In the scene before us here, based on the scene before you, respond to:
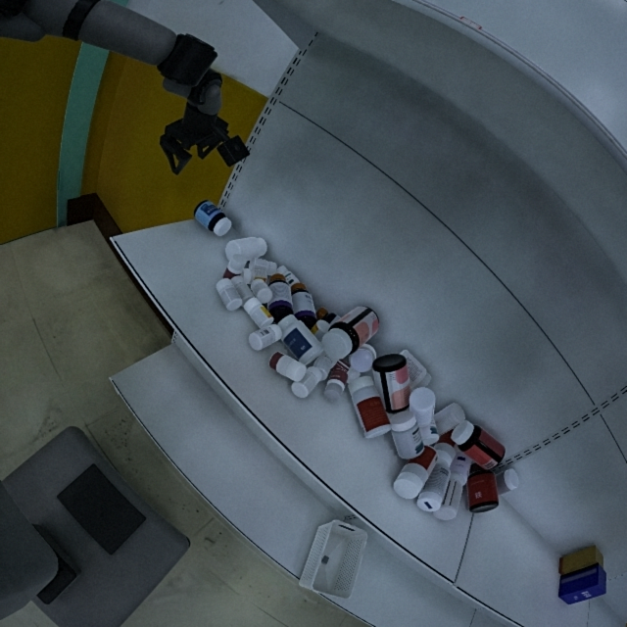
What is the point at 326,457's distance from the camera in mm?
435

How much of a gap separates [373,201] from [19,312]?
4.381ft

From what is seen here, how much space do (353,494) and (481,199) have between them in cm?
50.2

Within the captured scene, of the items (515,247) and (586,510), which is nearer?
(515,247)

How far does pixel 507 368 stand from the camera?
0.48 metres

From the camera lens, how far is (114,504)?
54.9 cm

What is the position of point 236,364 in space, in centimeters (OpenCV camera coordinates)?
(-12.0, 8.0, 46.4)

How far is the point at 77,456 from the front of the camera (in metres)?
0.57

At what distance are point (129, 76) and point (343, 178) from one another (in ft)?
3.64

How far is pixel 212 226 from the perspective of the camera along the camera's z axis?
628mm

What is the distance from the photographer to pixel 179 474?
859 millimetres

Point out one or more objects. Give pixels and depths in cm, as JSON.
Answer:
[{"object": "white bottle", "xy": [425, 405], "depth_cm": 47.6}, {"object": "white plastic basket", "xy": [344, 554], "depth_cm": 80.8}, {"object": "dark bottle", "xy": [205, 216], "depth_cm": 62.0}]

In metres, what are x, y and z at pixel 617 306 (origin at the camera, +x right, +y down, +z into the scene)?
(0.509, -0.012, 0.332)

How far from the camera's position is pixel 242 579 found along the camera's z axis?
0.71 metres

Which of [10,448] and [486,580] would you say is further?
[10,448]

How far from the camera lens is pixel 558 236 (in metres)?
0.36

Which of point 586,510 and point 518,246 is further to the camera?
point 586,510

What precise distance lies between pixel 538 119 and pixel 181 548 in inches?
40.22
